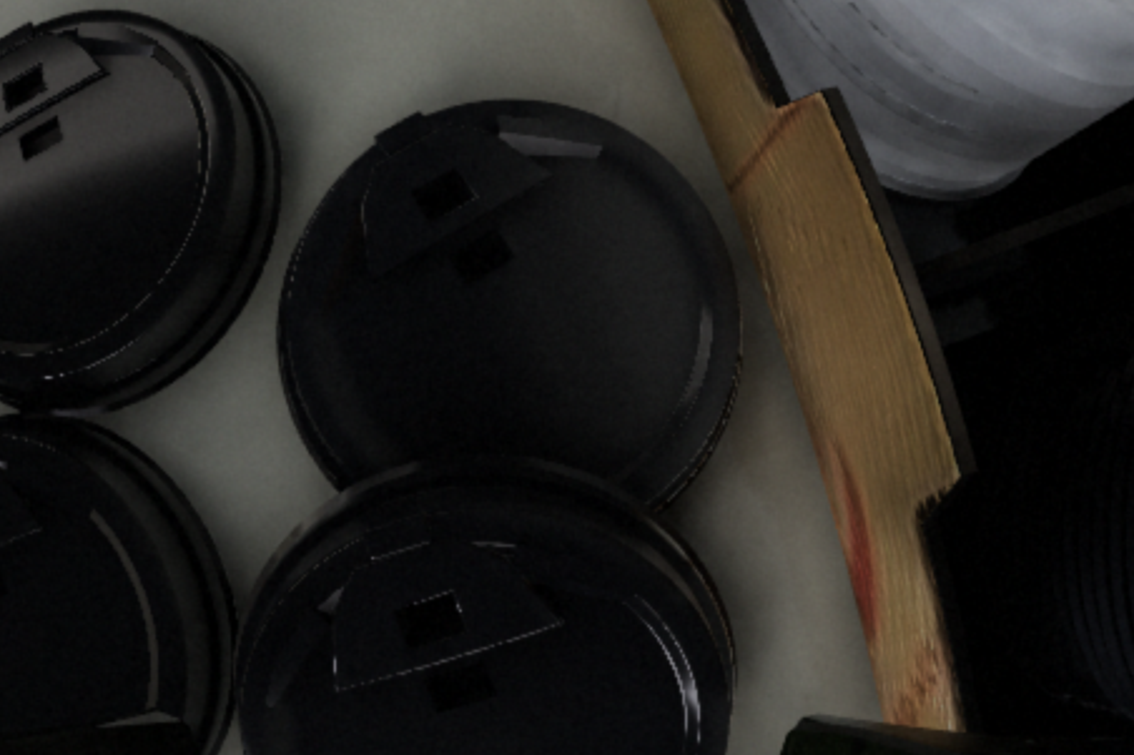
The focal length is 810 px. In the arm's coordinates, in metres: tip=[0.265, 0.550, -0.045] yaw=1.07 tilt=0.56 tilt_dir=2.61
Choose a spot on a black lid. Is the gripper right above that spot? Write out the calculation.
Black lid: at (470, 696)
Spot straight below the gripper: (480, 686)
Gap right in the image: about -0.002 m
Gap up in the image: about -0.002 m
Image right, in the arm's axes = (cos(yaw), sin(yaw)) = (cos(1.07), sin(1.07)) = (0.480, 0.877)
Image up, in the arm's axes = (-sin(yaw), cos(yaw)) = (-0.877, 0.480)
Move = gap right * image right + gap up * image up = -0.002 * (0.480, 0.877) + (-0.002) * (-0.877, 0.480) = (0.001, -0.003) m
Goal = tip + move = (0.265, 0.550) + (0.001, -0.003) = (0.266, 0.547) m
Distance to move = sqrt(0.001^2 + (-0.003)^2) = 0.003 m
Lined up (within 0.02 m)? 0.003 < 0.02, so yes
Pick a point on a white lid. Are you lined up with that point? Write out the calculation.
White lid: at (939, 46)
Spot straight below the gripper: (480, 686)
Gap right in the image: about 0.076 m
Gap up in the image: about 0.102 m
Image right, in the arm's axes = (cos(yaw), sin(yaw)) = (cos(1.07), sin(1.07)) = (0.480, 0.877)
Image up, in the arm's axes = (-sin(yaw), cos(yaw)) = (-0.877, 0.480)
Move = gap right * image right + gap up * image up = 0.076 * (0.480, 0.877) + 0.102 * (-0.877, 0.480) = (-0.053, 0.116) m
Goal = tip + move = (0.265, 0.550) + (-0.053, 0.116) = (0.212, 0.666) m
Distance to move = sqrt((-0.053)^2 + 0.116^2) = 0.128 m
Lined up (within 0.02 m)? 0.128 >= 0.02, so no
